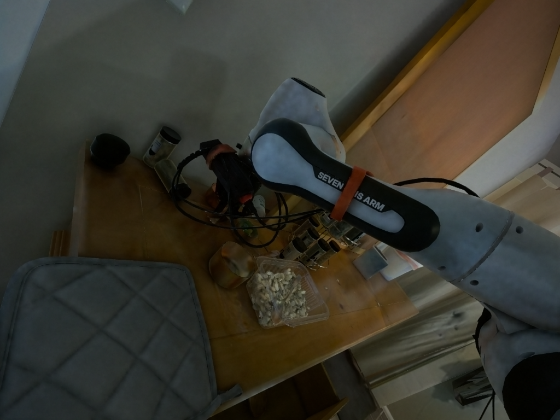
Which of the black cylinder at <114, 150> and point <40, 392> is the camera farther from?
black cylinder at <114, 150>
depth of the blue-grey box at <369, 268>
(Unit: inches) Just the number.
44.9
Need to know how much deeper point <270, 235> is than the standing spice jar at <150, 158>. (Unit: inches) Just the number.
8.5
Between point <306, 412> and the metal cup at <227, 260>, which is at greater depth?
point <306, 412>
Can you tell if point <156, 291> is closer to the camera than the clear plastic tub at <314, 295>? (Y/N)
Y
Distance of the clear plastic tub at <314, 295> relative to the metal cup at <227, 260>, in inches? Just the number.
8.7
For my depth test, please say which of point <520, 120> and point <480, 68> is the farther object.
point <520, 120>
